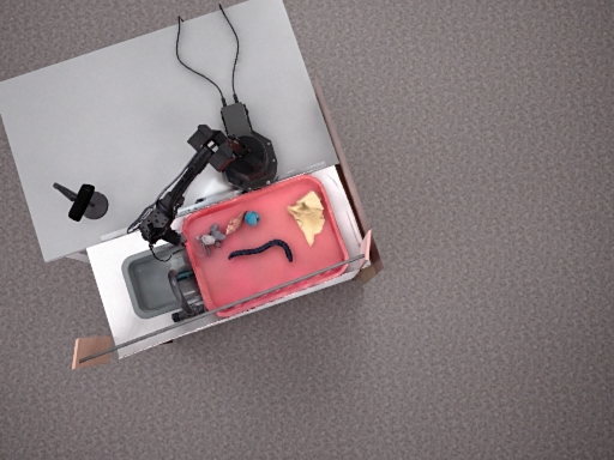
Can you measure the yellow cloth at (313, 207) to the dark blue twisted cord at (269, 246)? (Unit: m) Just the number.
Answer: 0.16
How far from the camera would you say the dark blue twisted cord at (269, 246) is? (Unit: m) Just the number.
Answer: 2.09
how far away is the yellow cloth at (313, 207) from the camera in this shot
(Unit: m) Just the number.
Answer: 2.08
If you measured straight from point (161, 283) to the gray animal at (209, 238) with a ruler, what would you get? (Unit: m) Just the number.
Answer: 0.22
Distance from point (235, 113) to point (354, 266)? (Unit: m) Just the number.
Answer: 0.53
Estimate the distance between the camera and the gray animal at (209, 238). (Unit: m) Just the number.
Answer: 2.07
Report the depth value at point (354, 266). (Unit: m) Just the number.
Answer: 2.11
